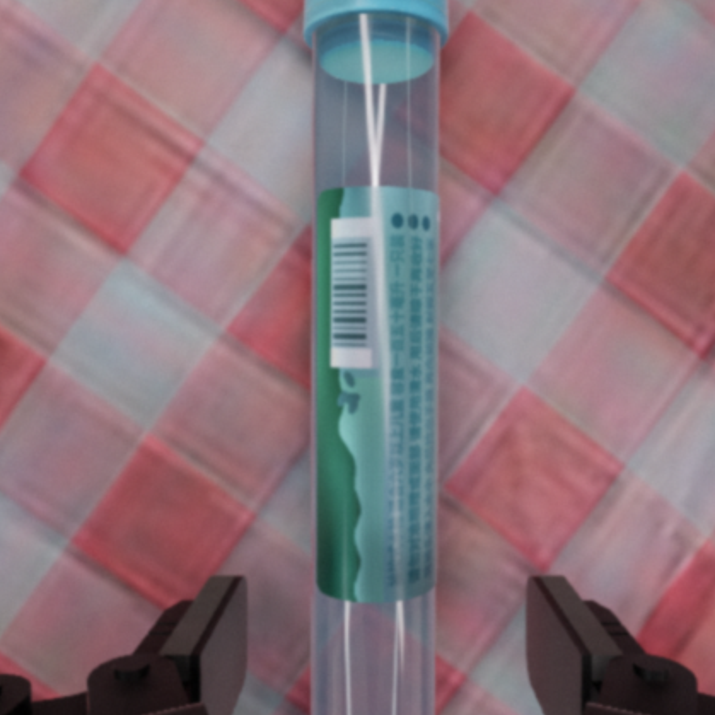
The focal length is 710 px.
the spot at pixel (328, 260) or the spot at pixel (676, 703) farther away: The spot at pixel (328, 260)
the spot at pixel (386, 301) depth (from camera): 137 mm
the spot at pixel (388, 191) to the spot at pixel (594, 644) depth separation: 23 mm
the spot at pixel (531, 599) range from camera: 142 mm
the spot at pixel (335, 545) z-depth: 142 mm
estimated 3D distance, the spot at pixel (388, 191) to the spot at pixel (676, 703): 95 mm
